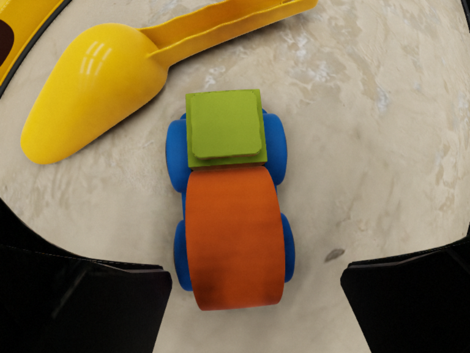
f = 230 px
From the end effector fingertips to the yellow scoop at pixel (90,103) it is 113 millimetres.
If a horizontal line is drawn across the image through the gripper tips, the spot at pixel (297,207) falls above it.
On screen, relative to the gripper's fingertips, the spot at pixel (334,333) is lower.
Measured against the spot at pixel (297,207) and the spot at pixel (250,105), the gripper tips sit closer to the spot at pixel (297,207).
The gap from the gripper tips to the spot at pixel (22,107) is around 206 millimetres.
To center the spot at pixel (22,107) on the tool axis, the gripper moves 180 millimetres left and 79 millimetres up.
